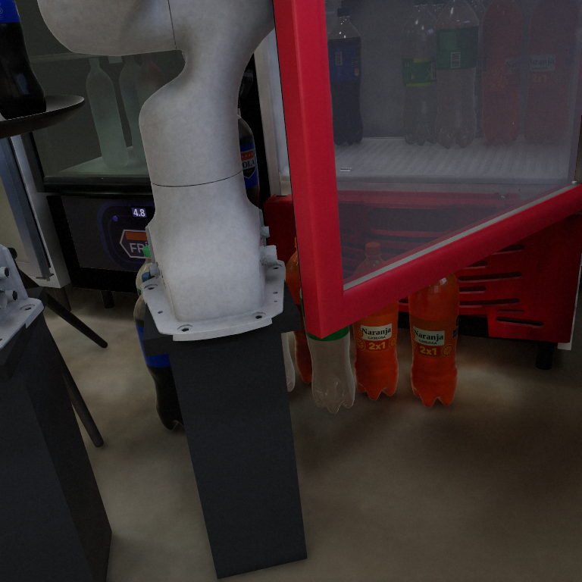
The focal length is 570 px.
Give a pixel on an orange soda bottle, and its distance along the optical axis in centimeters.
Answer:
[442,308], 106.8 centimeters

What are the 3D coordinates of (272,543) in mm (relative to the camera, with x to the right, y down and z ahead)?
(-28, 379, 854)

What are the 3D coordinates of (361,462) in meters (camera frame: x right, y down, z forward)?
(0.132, 0.320, 1.062)

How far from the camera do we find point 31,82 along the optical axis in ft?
3.367

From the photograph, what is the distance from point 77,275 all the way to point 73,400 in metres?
0.600

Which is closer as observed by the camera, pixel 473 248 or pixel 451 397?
pixel 473 248

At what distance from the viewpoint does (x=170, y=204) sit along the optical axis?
0.644m

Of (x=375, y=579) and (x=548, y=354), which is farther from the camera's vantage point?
(x=548, y=354)

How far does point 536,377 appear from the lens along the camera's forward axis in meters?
1.248

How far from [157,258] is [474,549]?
2.120ft

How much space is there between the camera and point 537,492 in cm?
95.9

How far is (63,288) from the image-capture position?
1757 millimetres

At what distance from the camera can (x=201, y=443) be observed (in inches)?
29.78

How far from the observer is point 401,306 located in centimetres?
126.6

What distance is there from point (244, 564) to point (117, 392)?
621 millimetres

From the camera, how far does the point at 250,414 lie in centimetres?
75.2

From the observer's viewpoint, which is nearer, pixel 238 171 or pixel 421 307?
pixel 238 171

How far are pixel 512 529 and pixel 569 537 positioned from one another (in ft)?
0.267

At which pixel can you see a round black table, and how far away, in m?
[62, 105], 1.181 m
